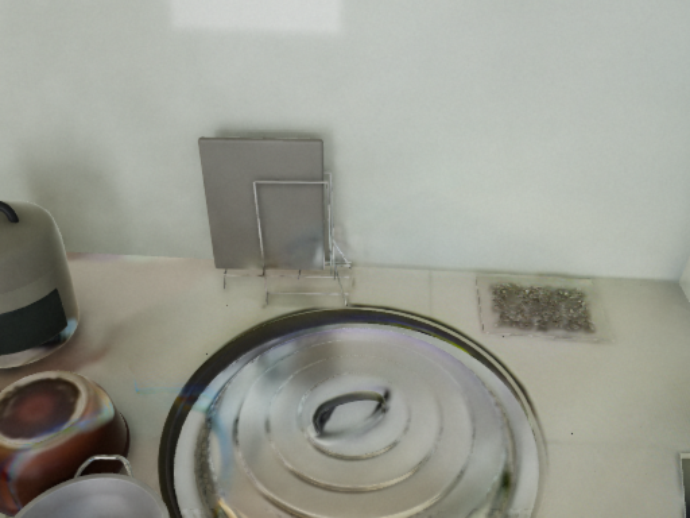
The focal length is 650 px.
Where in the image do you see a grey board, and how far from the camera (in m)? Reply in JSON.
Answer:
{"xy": [240, 166], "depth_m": 1.207}

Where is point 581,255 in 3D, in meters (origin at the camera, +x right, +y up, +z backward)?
(0.498, 0.007, -1.361)

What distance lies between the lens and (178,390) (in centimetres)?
112.7

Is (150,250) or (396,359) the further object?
(150,250)

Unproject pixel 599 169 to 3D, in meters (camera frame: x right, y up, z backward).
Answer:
(0.488, 0.172, -1.240)

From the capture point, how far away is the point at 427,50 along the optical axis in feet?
3.70

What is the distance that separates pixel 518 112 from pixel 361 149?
29.7cm

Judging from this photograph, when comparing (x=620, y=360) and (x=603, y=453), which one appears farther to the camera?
(x=620, y=360)

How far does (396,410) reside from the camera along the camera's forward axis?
100.7cm

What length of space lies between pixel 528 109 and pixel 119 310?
88.0 centimetres

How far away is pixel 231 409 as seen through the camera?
104.2cm

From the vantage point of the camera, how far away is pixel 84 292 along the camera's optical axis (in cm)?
133.9

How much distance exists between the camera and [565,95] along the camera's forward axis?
1.16 metres

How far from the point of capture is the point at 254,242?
1309mm

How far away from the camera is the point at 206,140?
3.864 feet

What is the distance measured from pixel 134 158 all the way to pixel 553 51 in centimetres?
81.8

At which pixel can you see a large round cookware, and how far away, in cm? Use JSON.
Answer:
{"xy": [263, 331], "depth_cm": 124.4}

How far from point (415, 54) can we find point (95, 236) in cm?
79.5

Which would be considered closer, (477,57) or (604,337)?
(477,57)
